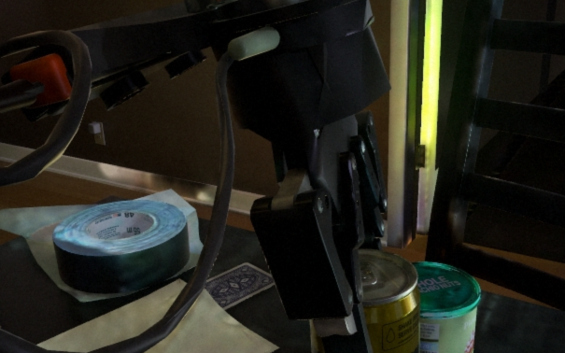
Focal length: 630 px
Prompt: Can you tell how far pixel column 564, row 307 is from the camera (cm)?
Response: 97.6

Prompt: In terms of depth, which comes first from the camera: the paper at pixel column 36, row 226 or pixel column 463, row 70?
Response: paper at pixel column 36, row 226

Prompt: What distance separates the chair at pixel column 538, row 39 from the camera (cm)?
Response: 97.6

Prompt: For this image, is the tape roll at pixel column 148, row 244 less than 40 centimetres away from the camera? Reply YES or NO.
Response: NO

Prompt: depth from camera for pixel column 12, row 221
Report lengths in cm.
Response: 84.6

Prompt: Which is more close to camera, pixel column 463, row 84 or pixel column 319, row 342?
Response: pixel column 319, row 342

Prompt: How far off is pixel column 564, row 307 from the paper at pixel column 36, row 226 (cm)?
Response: 78.6

